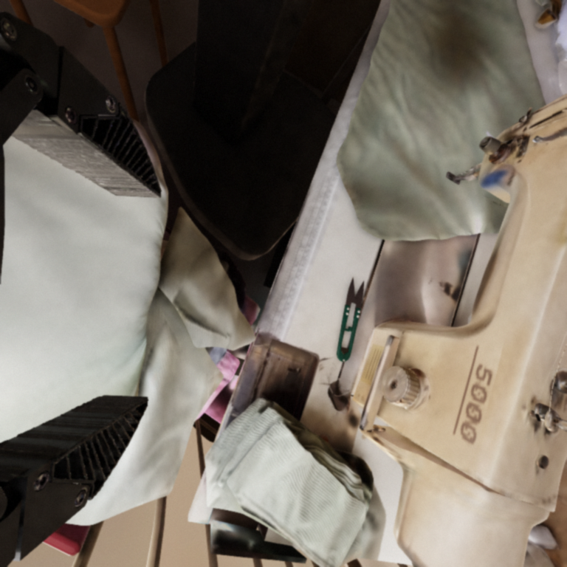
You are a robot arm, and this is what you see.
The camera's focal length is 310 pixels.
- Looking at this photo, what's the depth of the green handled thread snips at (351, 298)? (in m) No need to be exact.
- 0.47 meters
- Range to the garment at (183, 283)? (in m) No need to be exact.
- 0.29 meters
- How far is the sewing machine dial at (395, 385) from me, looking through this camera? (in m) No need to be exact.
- 0.37 meters
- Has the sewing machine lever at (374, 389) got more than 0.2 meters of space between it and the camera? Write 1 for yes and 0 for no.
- 1
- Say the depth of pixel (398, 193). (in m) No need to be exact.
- 0.50 meters
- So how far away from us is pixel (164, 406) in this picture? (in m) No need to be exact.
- 0.28 meters
